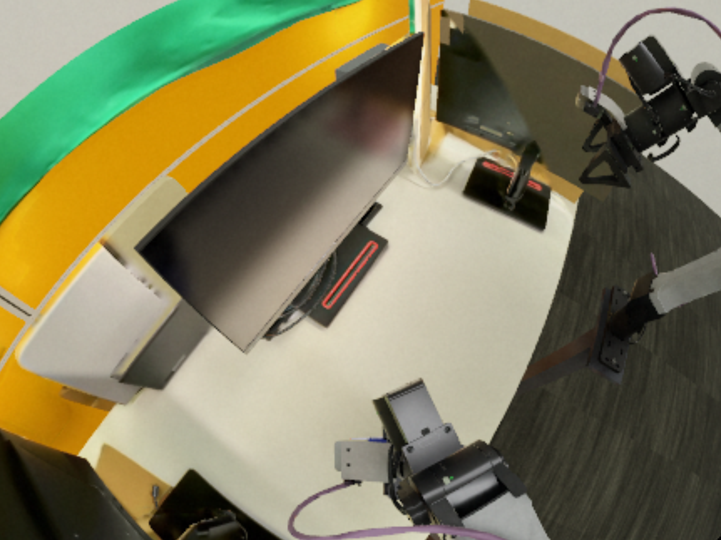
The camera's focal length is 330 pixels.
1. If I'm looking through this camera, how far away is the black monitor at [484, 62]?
56.4 centimetres.
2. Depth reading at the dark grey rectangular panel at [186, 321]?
50.2 centimetres.
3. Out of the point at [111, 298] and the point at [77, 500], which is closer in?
The point at [77, 500].
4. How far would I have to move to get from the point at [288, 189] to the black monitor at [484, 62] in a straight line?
54.1 centimetres.
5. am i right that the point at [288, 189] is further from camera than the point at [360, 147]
No.
